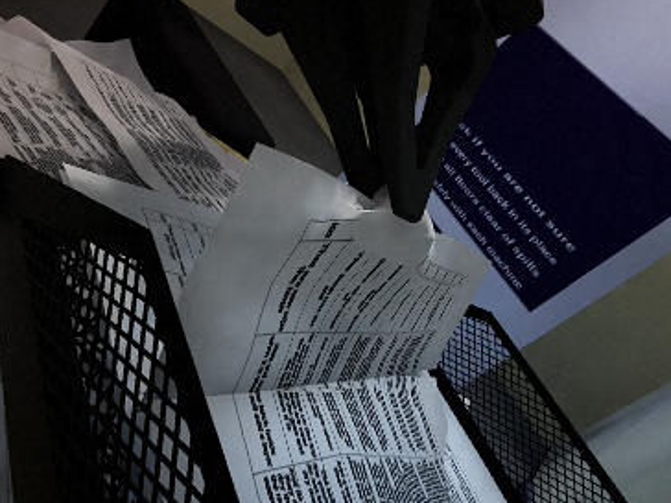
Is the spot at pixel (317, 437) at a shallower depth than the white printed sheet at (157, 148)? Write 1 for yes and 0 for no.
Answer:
1
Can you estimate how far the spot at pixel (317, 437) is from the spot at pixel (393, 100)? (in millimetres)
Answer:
Roughly 107mm
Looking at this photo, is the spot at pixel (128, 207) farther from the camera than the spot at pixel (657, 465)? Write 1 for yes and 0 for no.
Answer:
0
